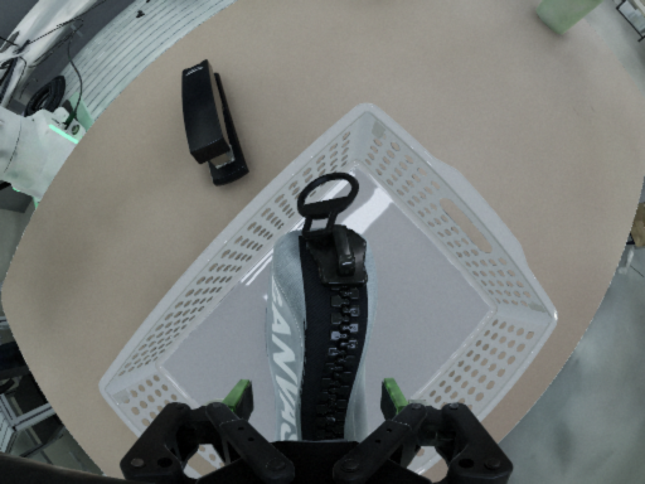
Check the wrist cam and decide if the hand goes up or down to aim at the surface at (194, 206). up
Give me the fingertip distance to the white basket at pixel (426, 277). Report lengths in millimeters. 126 millimetres
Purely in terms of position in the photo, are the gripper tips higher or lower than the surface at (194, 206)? lower
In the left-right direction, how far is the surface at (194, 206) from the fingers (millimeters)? 111 millimetres to the left
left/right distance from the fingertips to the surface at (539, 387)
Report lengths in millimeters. 250 millimetres to the right
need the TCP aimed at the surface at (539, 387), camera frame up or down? down
